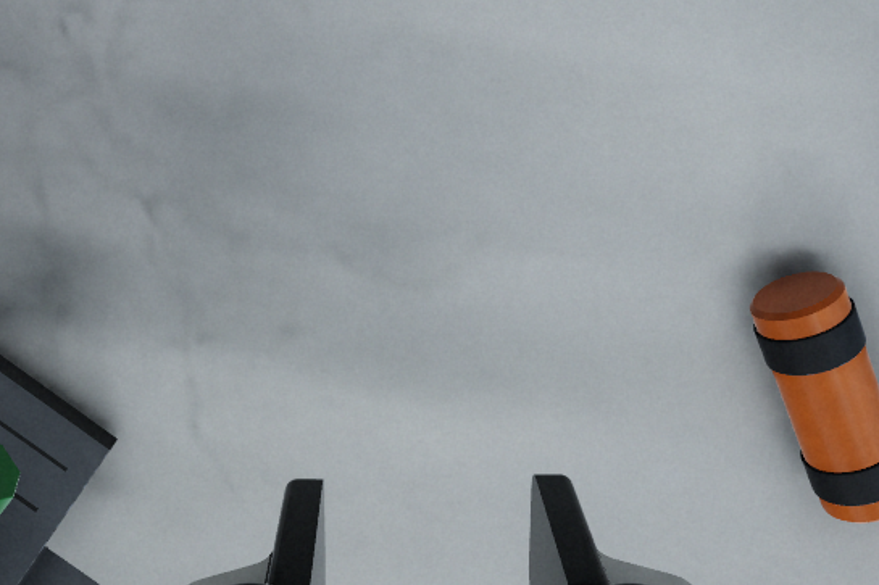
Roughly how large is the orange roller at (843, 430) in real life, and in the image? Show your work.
Real size: about 5.9 cm
Edges: (790, 275), (874, 521)
Size in pixels = sqrt((874 - 790)^2 + (521 - 275)^2) = 260 px
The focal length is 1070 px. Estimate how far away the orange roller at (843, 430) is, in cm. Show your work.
Distance = focal length * real size / size in pixels = 1070 * 5.9 / 260 = 24.3 cm
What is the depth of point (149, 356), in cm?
27.6
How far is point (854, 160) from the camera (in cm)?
23.8
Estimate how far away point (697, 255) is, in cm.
24.9
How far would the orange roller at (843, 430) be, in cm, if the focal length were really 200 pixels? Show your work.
Distance = focal length * real size / size in pixels = 200 * 5.9 / 260 = 4.5 cm
